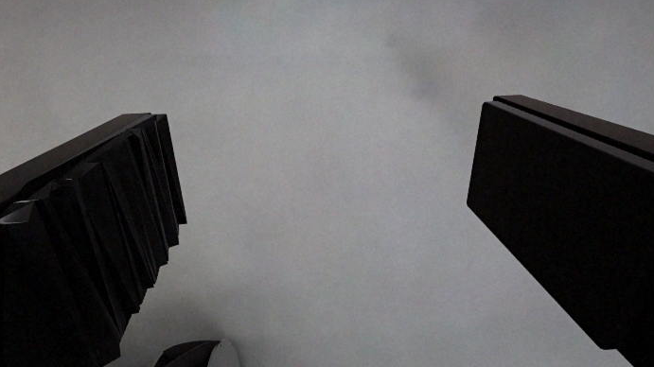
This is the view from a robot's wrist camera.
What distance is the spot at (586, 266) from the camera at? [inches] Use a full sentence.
The spot at (586, 266) lies at roughly 2.1 in from the camera.
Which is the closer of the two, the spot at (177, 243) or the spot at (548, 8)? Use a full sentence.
In the depth comparison of the spot at (177, 243) and the spot at (548, 8), the closer one is the spot at (177, 243).
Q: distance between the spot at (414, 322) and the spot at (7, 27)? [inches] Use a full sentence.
The distance separating the spot at (414, 322) and the spot at (7, 27) is roughly 27.4 in.
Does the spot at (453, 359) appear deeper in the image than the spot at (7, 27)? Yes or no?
yes
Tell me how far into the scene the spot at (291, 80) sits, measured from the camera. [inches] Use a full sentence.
In this image, the depth of the spot at (291, 80) is roughly 18.4 in.
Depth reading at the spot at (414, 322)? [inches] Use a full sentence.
Relative to the camera, the spot at (414, 322) sits at a depth of 22.1 in.
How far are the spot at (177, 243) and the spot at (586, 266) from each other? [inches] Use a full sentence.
The direct distance between the spot at (177, 243) and the spot at (586, 266) works out to 3.1 in.
